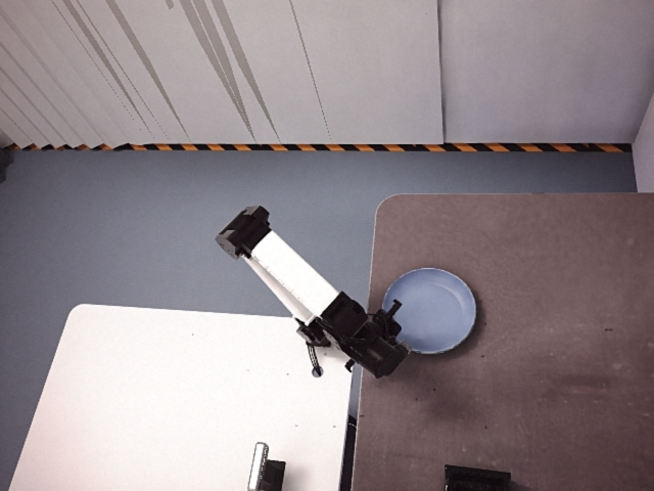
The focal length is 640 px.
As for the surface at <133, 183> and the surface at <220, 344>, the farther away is the surface at <133, 183>.
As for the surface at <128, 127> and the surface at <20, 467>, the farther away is the surface at <128, 127>.
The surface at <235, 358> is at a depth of 1.4 m.
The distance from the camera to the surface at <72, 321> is 1.5 m.
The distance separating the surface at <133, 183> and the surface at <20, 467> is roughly 1.5 m.
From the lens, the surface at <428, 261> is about 1.4 m away.
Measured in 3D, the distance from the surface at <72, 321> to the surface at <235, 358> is 0.4 m.
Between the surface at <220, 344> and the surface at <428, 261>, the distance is 0.5 m.
